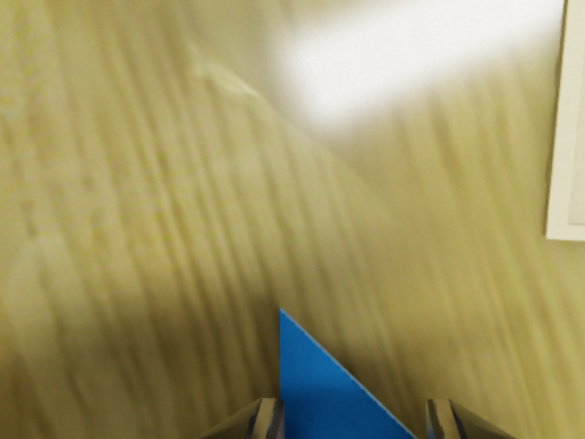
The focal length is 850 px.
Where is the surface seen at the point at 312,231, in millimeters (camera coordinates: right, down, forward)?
(5, 3, 200)

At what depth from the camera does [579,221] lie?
0.193 metres

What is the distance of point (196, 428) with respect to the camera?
0.211 metres

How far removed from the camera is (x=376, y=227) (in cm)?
19.9

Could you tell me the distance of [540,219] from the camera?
196mm

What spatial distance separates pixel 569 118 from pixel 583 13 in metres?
0.023

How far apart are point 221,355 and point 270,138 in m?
0.054

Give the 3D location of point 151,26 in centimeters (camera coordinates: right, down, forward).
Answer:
(-3.2, -4.4, 19.5)

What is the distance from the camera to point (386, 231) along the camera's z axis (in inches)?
7.84

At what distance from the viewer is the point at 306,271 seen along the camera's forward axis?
202 millimetres

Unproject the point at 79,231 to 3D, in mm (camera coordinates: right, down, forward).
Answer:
(-50, 3, 205)

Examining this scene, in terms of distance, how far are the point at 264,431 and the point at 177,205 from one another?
0.218 ft

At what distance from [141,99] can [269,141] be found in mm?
31

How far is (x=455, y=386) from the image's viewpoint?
0.204 metres

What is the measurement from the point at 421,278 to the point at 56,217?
87 millimetres

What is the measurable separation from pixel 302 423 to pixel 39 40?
10.4 centimetres

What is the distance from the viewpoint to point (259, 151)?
0.650 feet

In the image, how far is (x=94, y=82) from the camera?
0.199 meters
